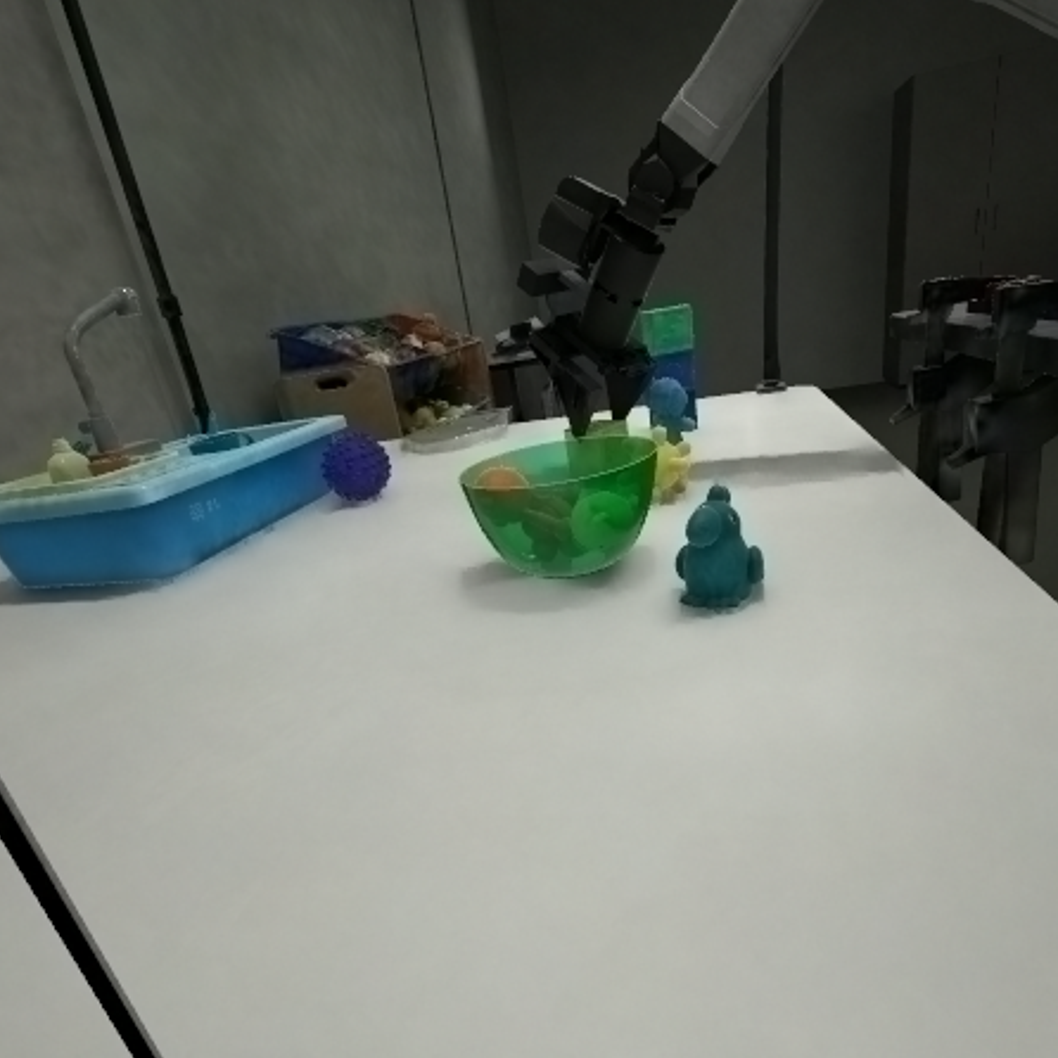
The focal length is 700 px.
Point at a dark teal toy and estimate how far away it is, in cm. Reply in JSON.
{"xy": [715, 532], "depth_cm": 42.0}
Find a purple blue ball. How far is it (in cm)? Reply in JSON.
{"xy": [352, 459], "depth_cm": 84.7}
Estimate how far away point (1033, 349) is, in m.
0.518
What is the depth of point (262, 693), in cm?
43.4
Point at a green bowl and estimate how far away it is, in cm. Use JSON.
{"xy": [606, 518], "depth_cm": 47.9}
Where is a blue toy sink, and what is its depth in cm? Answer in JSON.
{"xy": [119, 492], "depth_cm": 63.9}
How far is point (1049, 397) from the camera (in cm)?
53.3
